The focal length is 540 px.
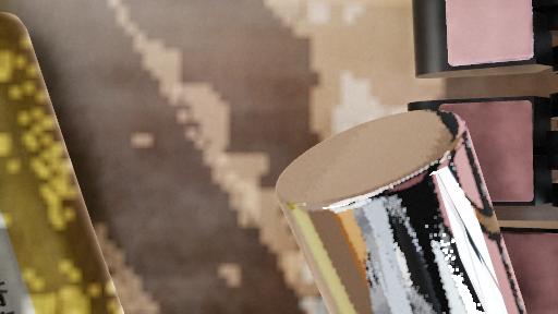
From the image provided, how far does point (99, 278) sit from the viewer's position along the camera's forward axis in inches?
5.64

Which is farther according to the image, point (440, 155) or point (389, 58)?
point (389, 58)

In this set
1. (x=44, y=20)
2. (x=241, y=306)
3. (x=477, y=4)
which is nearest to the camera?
(x=477, y=4)

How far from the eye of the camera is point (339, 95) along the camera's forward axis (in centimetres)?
19.5

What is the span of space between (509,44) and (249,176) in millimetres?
96

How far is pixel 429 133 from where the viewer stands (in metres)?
0.10

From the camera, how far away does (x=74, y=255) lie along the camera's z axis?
13.7cm

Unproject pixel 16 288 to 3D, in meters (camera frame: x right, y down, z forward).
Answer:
(-0.062, 0.031, 0.127)

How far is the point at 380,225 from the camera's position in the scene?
0.302 feet

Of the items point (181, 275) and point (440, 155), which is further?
point (181, 275)

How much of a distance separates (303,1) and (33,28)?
3.49 inches

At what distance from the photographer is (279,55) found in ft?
0.62

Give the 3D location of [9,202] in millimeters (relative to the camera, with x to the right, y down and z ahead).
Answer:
(-64, 11, 128)

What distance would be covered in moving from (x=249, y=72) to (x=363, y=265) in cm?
10.4

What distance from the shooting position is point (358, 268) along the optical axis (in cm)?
9.7

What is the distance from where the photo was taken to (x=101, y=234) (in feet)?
0.56

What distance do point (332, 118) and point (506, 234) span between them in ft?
0.25

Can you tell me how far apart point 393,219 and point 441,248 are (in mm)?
11

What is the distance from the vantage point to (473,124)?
128 mm

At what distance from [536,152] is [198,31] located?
109 mm

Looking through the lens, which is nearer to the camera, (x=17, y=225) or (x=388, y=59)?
(x=17, y=225)

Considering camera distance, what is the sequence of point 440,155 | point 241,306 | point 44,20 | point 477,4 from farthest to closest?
1. point 241,306
2. point 44,20
3. point 477,4
4. point 440,155

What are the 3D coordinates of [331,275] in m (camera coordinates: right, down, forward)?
(0.010, 0.022, 0.102)
